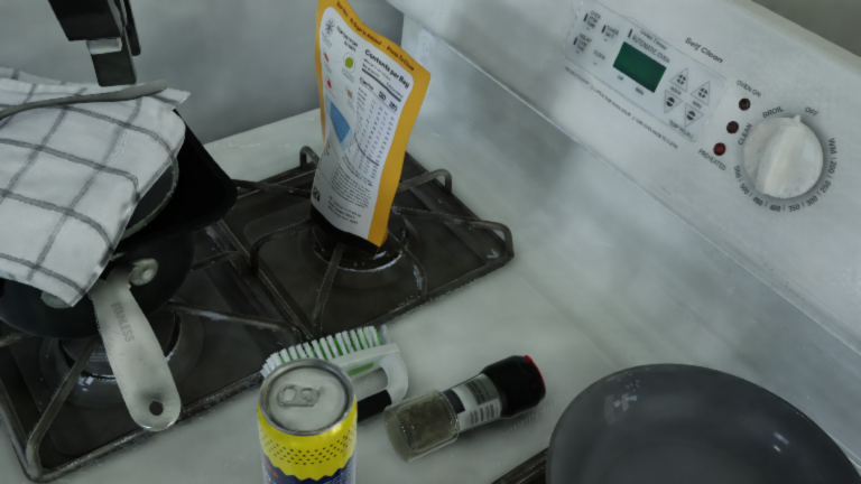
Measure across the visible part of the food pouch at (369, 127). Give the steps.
True size ≈ 18.7 cm
Endpoints: (366, 252), (373, 31)
Apparent size = √((373 − 366)² + (252 − 31)²) = 221 px
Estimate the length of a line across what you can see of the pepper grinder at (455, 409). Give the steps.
True size ≈ 12.3 cm
Endpoints: (389, 438), (541, 373)
Apparent size = √((541 − 389)² + (438 − 373)²) = 165 px
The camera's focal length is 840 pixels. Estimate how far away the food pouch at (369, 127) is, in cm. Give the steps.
Distance from the camera = focal length × true size ÷ apparent size = 840 × 18.7 ÷ 221 = 71.1 cm
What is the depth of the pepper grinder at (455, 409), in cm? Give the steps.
Distance from the camera = focal length × true size ÷ apparent size = 840 × 12.3 ÷ 165 = 62.6 cm
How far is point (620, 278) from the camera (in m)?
0.75
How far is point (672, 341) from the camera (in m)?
0.71
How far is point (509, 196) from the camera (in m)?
0.83
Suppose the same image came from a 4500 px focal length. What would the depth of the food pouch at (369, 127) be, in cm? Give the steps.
Distance from the camera = focal length × true size ÷ apparent size = 4500 × 18.7 ÷ 221 = 380.8 cm
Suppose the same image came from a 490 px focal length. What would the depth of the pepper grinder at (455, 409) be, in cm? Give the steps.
Distance from the camera = focal length × true size ÷ apparent size = 490 × 12.3 ÷ 165 = 36.5 cm
